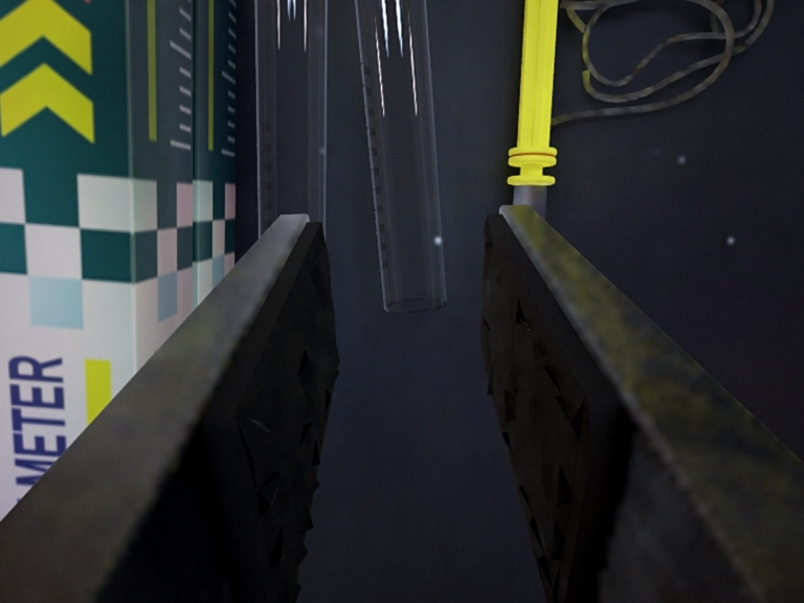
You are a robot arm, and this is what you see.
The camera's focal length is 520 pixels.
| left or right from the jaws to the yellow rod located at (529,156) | Right. |
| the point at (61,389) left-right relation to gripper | Left. |
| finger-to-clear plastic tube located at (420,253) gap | 2.6 inches. |
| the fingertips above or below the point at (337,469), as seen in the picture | Above. |
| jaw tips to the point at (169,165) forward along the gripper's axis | 1.8 inches. |
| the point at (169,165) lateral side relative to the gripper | Left. |
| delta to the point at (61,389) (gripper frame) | Left: 2.8 inches; down: 1.2 inches; forward: 0.8 inches. |
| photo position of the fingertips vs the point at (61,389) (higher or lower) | Higher. |
